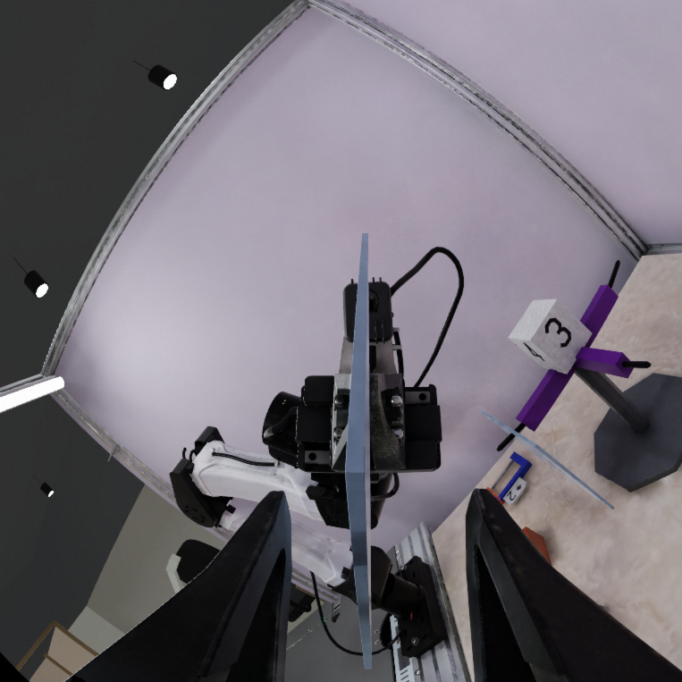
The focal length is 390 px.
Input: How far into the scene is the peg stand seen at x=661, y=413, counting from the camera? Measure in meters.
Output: 0.359 meters
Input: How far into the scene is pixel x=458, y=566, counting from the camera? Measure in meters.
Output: 0.552 meters
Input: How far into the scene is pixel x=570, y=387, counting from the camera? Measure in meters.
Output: 0.597 meters
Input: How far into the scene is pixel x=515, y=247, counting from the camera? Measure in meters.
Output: 0.666 meters
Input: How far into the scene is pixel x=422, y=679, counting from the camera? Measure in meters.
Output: 0.413 meters
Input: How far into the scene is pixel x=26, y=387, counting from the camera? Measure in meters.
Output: 0.545 meters
